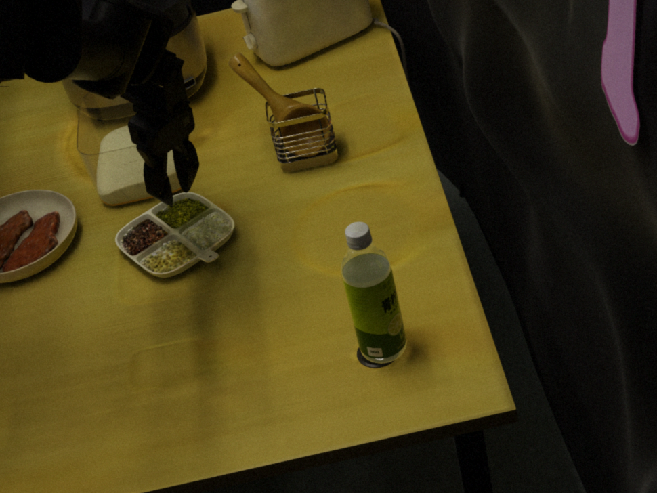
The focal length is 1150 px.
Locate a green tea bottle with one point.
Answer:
[385, 328]

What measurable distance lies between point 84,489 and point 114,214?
56.6 cm

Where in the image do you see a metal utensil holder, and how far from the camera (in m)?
[290, 163], 1.884 m

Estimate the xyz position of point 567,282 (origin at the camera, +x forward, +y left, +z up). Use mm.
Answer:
(2093, -435, -65)

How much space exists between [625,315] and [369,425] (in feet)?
1.320

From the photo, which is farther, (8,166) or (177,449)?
(8,166)

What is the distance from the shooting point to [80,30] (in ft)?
4.314

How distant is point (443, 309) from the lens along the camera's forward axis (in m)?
1.594

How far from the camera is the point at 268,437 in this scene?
1.482 metres

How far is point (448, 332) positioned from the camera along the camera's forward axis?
61.43 inches

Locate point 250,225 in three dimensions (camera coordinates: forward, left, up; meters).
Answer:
(1.815, 0.123, 0.033)

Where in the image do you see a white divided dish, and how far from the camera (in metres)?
[206, 254], 1.747 metres

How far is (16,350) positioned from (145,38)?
1.663ft

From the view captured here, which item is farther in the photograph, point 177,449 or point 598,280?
point 598,280

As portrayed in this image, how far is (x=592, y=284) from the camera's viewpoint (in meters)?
1.856

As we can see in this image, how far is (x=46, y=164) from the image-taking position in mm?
2056

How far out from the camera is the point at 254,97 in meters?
2.091

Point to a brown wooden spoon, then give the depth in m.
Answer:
(278, 101), 1.866 m

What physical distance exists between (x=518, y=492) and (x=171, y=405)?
887 mm

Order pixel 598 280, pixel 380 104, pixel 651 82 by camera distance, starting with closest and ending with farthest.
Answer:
1. pixel 651 82
2. pixel 598 280
3. pixel 380 104

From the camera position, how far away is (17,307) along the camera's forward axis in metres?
1.774
